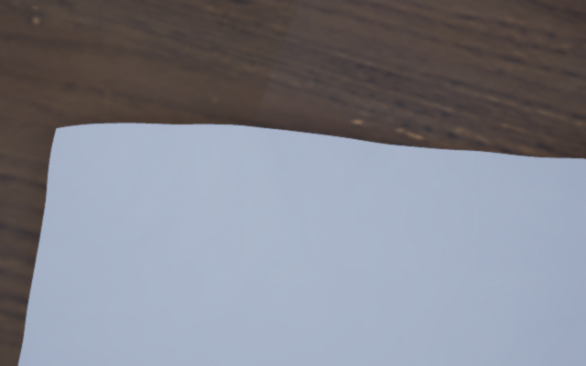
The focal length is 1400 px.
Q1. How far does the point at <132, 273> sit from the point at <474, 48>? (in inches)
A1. 4.6

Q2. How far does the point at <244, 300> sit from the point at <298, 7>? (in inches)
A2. 3.6

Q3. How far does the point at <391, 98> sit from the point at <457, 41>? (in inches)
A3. 1.1

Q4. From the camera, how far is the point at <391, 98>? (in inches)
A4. 15.1

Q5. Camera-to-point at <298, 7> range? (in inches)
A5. 15.6

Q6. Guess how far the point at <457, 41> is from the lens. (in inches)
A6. 15.4

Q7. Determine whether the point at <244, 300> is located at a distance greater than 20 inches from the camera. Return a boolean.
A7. false

